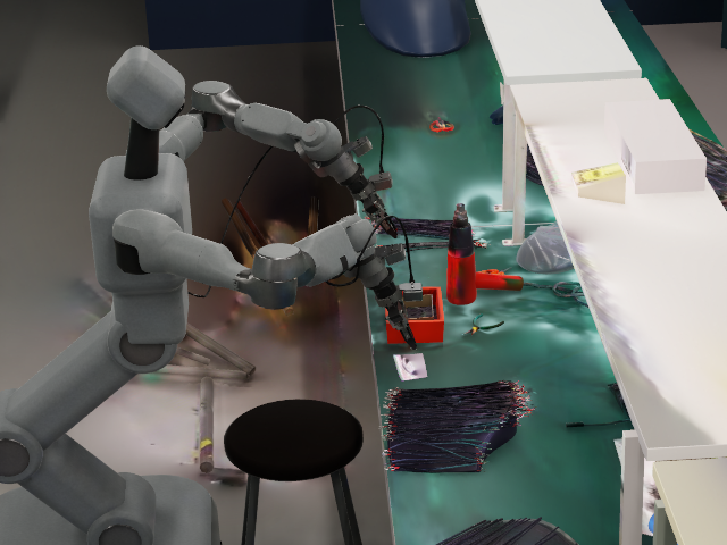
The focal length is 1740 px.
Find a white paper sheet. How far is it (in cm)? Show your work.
Pixel: (406, 371)
Opposite edges: (396, 368), (424, 363)
Apparent size = sqrt((424 - 396)^2 + (368 - 363)^2) = 28 px
Actual size: about 6.6 cm
Depth = focal length * actual size / apparent size = 1740 * 6.6 / 28 = 410.1 cm
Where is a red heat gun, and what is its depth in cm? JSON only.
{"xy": [460, 233], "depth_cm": 405.9}
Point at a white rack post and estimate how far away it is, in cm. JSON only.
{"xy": [519, 159], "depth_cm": 433.9}
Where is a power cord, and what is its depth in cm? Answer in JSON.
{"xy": [574, 294], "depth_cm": 412.1}
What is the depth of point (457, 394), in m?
3.618
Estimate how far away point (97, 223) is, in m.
3.668
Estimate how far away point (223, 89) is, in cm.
422.7
